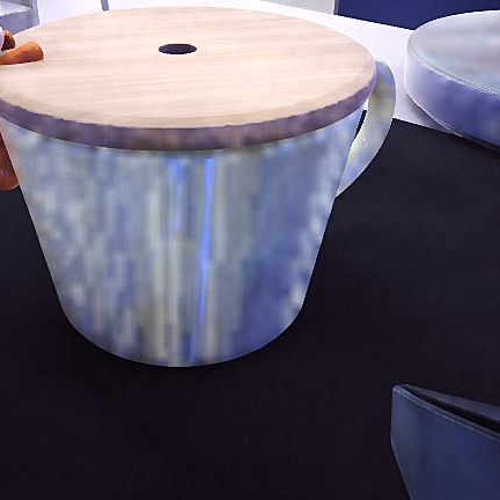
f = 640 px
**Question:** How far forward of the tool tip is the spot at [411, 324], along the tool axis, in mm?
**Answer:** about 77 mm

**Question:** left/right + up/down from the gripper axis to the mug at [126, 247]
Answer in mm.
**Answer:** 8 mm to the left, then 26 mm up

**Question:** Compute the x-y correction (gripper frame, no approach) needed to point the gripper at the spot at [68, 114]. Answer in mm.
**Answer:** 18 mm to the left, then 56 mm up

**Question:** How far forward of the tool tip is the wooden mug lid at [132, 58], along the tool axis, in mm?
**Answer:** about 54 mm

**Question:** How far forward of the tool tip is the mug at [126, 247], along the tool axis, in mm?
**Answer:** about 36 mm

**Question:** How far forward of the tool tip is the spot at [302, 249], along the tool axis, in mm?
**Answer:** about 53 mm

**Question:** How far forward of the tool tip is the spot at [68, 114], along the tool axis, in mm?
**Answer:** about 22 mm

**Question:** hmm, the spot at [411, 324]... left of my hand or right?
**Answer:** right

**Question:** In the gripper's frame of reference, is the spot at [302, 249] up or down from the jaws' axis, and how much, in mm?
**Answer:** 24 mm up

